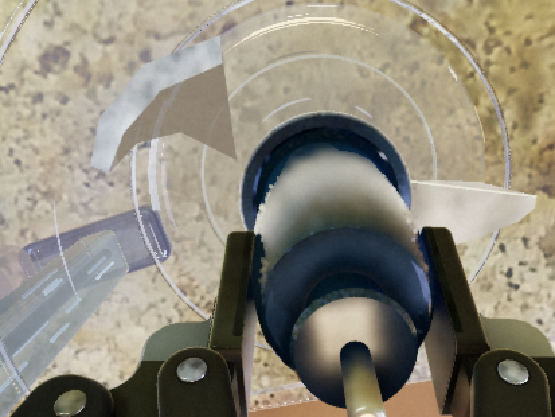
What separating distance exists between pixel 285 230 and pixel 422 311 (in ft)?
0.099

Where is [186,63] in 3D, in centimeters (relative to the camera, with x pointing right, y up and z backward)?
(-3.5, 5.5, -21.5)

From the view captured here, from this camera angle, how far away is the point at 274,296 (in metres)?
0.104

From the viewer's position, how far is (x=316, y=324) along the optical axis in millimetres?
86

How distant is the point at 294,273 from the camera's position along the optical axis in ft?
0.336

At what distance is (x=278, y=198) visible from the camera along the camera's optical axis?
13.2 cm

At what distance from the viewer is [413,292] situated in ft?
0.335

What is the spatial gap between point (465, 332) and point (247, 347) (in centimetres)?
4.3

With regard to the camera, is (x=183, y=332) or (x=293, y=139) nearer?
(x=183, y=332)

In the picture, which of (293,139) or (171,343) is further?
(293,139)

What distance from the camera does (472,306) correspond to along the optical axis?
106 millimetres

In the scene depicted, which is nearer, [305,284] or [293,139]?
[305,284]

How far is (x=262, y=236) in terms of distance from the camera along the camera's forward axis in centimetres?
12.1

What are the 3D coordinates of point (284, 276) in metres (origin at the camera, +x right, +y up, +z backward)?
(0.001, -0.012, -0.103)

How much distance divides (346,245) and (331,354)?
2.2 centimetres

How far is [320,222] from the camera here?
104mm

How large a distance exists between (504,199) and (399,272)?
0.425ft
